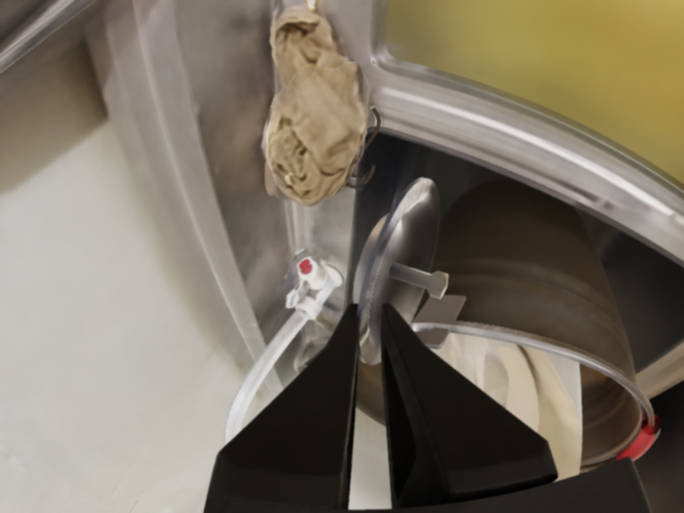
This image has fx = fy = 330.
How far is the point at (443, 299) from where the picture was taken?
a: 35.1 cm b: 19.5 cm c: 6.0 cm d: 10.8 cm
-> b
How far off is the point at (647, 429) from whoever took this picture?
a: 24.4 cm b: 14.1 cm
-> b
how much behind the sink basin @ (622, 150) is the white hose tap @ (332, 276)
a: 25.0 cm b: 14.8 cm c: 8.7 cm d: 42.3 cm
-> a
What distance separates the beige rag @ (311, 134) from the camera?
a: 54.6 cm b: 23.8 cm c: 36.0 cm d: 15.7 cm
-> b
